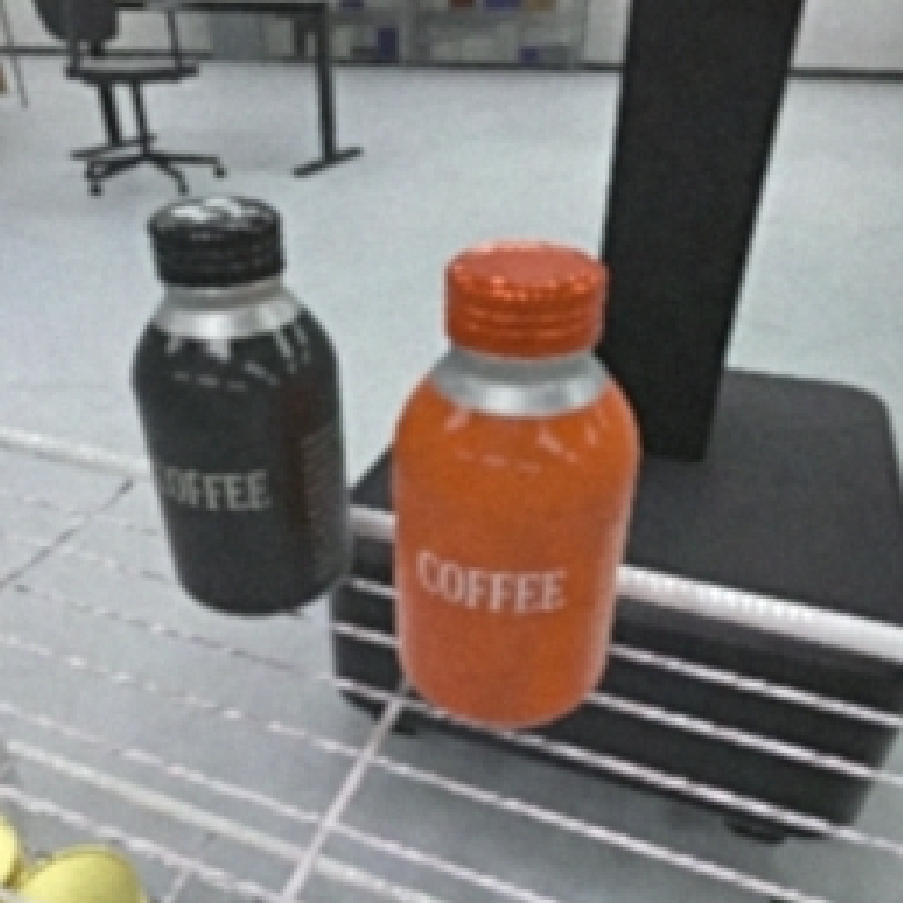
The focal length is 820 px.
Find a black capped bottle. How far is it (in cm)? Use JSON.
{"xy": [225, 369], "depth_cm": 22.8}
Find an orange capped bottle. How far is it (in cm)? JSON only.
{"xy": [481, 484], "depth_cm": 19.1}
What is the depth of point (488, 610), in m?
0.210
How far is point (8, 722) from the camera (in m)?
1.026
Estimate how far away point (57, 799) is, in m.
0.929
